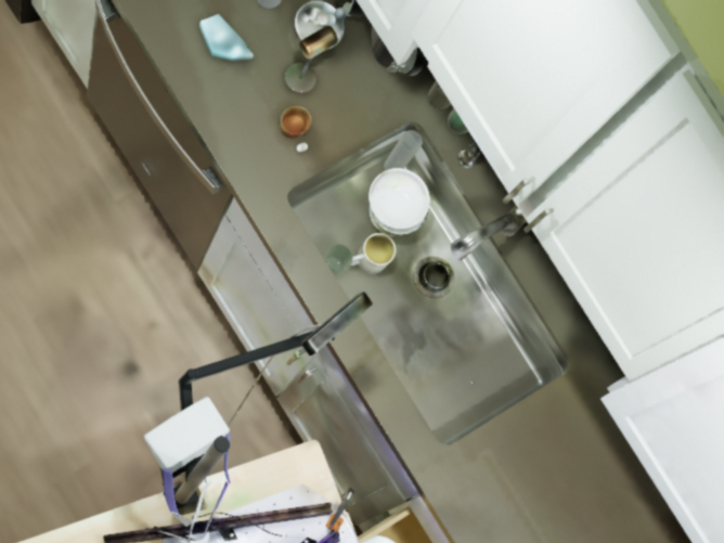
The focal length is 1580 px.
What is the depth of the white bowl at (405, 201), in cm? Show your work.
Physical span ≈ 15.1 cm
Edges: (371, 184), (427, 212)
Span in pixels = √((427 - 371)² + (212 - 184)²) = 63 px
Distance from the camera = focal length × physical span / span in pixels = 1580 × 15.1 / 63 = 378.7 cm
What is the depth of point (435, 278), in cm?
399.9
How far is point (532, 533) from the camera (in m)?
3.70
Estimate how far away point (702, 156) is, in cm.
252.5
